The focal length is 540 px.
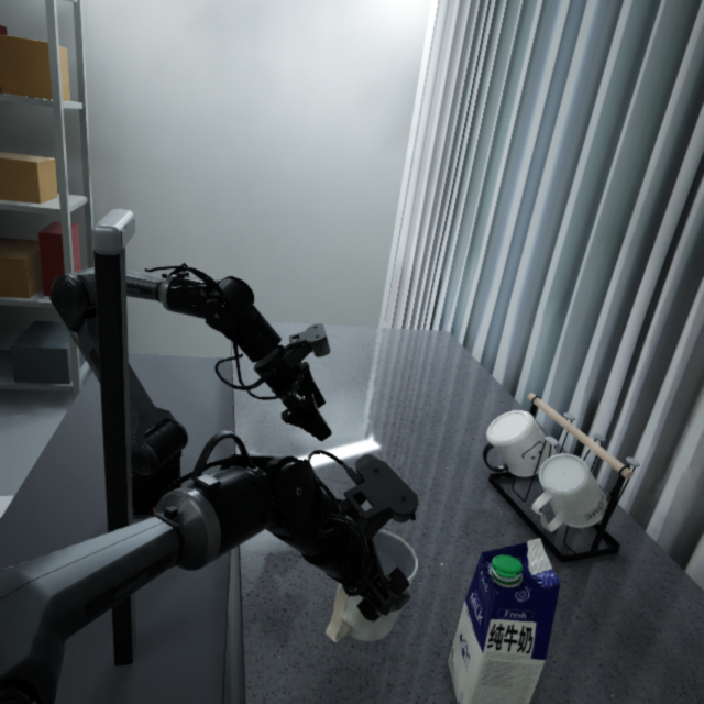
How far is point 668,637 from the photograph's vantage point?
75.4 centimetres

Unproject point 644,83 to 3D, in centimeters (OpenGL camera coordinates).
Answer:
(56.5, 52.1, -104.1)

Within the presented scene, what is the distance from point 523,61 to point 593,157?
1.600ft

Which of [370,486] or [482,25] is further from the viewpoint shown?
[482,25]

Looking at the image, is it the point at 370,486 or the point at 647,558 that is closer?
the point at 370,486

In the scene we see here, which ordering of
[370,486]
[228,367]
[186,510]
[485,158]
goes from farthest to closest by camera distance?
[485,158] → [228,367] → [370,486] → [186,510]

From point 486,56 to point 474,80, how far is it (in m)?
0.088

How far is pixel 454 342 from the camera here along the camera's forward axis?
1.755 metres

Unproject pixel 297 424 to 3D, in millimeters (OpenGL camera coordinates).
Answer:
(-79, -104, -778)

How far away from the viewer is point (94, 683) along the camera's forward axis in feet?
2.167

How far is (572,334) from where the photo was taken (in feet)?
4.006

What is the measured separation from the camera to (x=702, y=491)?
2.881 feet

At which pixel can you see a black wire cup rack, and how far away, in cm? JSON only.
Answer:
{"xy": [534, 398], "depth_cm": 100.3}

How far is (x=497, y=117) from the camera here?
5.278 ft

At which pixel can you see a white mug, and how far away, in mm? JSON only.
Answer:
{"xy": [563, 480], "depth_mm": 824}

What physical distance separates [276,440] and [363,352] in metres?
0.553

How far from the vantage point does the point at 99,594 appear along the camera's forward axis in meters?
0.294

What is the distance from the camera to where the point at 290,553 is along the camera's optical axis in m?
0.804

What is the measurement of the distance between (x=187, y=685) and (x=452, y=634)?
13.54 inches
